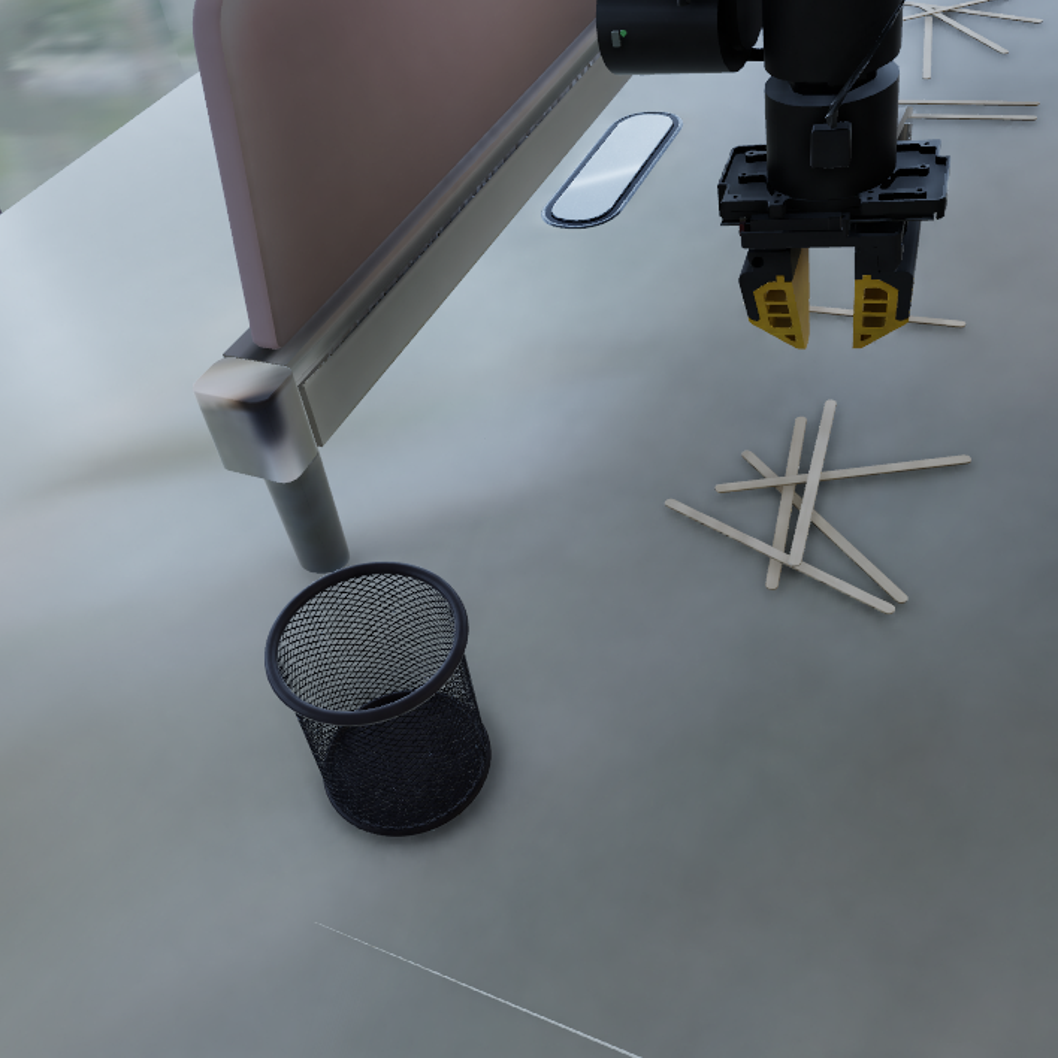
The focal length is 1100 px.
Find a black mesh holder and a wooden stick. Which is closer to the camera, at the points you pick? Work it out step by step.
Black mesh holder: pixel (434, 803), depth ≈ 50.6 cm
Wooden stick: pixel (821, 444), depth ≈ 64.3 cm
Comparison: 50.6 < 64.3
Closer: black mesh holder
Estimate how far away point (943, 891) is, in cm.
44.7
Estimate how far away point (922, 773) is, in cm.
48.7
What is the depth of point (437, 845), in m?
0.511
